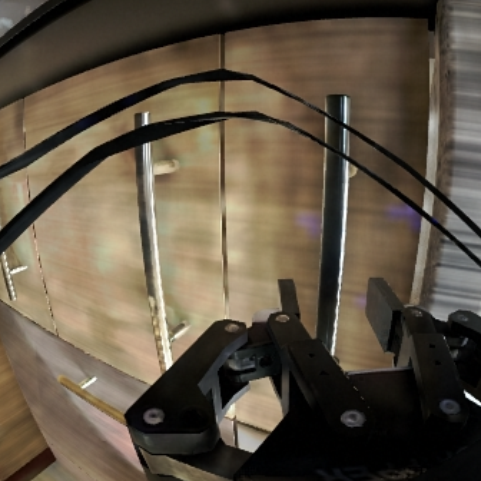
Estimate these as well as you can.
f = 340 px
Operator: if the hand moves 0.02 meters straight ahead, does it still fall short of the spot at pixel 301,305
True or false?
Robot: true
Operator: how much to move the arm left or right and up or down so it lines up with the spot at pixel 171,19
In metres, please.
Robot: left: 0.09 / up: 0.16
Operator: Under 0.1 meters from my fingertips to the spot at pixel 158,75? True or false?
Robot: false
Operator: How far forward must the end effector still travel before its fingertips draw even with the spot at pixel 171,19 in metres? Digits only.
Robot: 0.06
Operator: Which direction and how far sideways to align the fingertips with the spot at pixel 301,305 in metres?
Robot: left: 0.01
